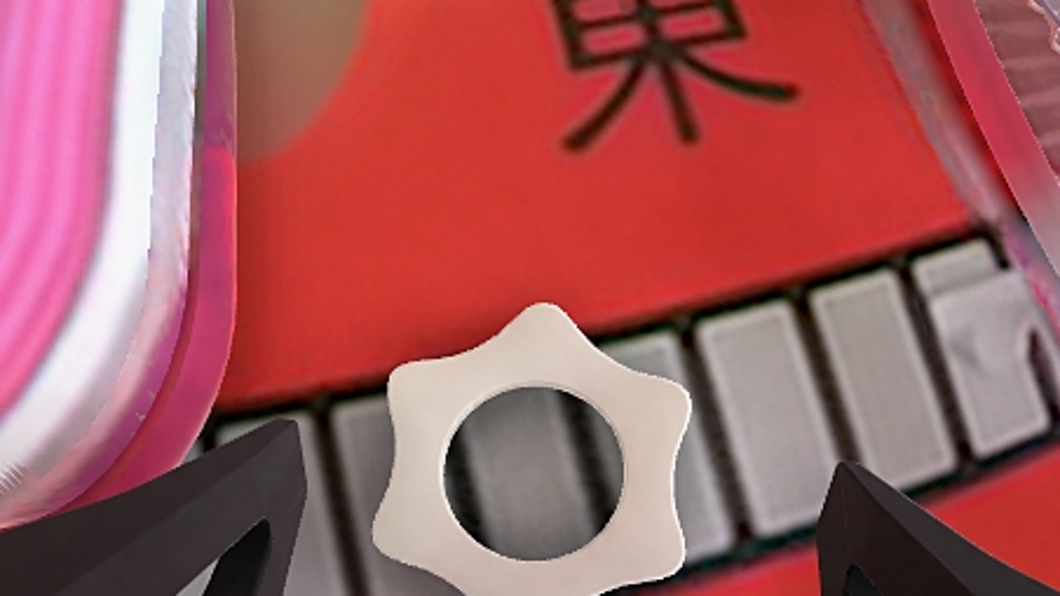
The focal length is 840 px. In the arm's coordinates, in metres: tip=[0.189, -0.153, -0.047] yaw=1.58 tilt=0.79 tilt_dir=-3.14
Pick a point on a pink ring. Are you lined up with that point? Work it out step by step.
Pink ring: at (1044, 191)
Going straight down, the gripper lands at: (562, 492)
Offset right in the image ≈ 0.093 m
Offset up in the image ≈ 0.058 m
Image right, in the arm's axes = (cos(yaw), sin(yaw)) = (cos(1.58), sin(1.58)) = (-0.009, 1.000)
Image up, in the arm's axes = (-sin(yaw), cos(yaw)) = (-1.000, -0.009)
Move = offset right * image right + offset up * image up = 0.093 * (-0.009, 1.000) + 0.058 * (-1.000, -0.009) = (-0.059, 0.092) m
Target = tip + move = (0.189, -0.153) + (-0.059, 0.092) = (0.130, -0.061) m
Distance to move = sqrt((-0.059)^2 + 0.092^2) = 0.109 m
Lined up (within 0.02 m)? 0.109 >= 0.02, so no
